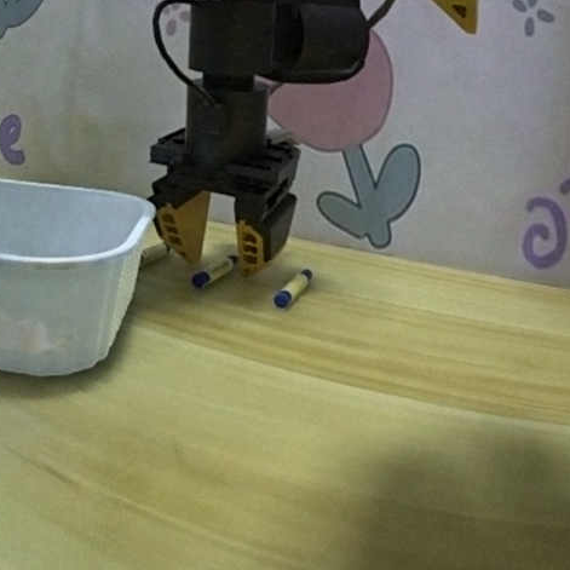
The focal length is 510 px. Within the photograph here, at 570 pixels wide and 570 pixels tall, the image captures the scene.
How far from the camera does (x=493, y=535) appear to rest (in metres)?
0.16

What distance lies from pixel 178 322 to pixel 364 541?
0.18 m

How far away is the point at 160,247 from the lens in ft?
1.33

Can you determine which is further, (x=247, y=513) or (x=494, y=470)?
(x=494, y=470)

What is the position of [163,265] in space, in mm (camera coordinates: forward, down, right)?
(393, -14, -95)

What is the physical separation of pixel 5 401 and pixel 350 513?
145 millimetres

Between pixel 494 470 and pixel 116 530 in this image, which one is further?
pixel 494 470

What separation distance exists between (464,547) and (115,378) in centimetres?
16.6

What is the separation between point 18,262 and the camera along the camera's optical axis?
0.18 metres

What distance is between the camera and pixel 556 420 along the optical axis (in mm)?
237

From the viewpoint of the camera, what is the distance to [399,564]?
14.8 cm

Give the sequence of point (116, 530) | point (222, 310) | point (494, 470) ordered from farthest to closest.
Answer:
point (222, 310)
point (494, 470)
point (116, 530)

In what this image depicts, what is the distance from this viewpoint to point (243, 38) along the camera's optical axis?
11.18 inches

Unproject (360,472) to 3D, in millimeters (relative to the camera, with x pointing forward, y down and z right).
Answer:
(193, 74, 30)

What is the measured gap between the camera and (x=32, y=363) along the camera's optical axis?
20.9 cm

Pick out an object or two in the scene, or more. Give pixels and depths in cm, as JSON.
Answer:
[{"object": "white plastic storage box", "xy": [33, 291], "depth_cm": 19.2}]

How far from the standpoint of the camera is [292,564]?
0.14m

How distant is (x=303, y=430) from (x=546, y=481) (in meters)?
0.11
